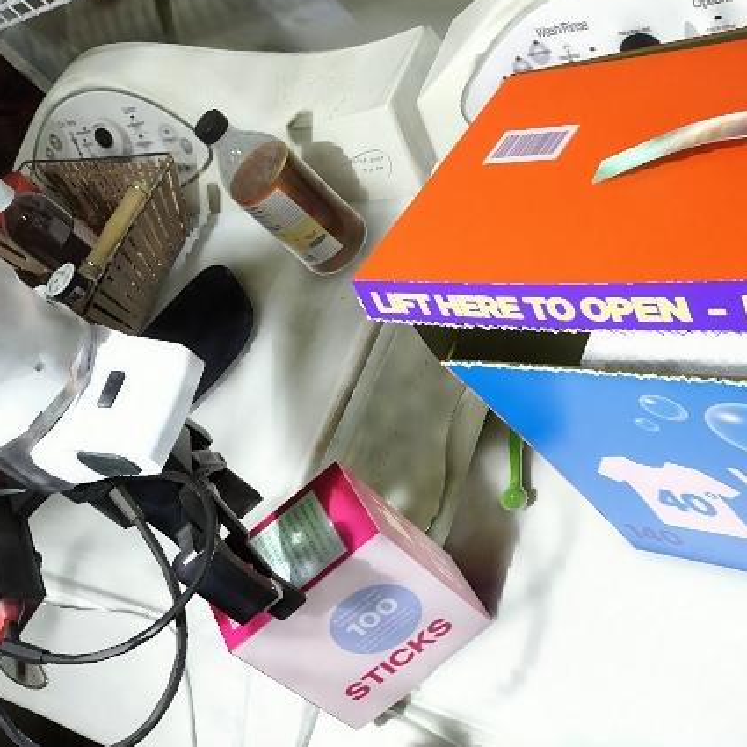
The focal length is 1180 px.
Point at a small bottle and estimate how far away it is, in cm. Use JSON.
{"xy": [287, 211], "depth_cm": 103.5}
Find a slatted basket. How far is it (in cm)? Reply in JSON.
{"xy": [167, 229], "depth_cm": 126.4}
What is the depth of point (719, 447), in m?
0.539
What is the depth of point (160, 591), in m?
1.030
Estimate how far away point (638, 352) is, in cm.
64.5
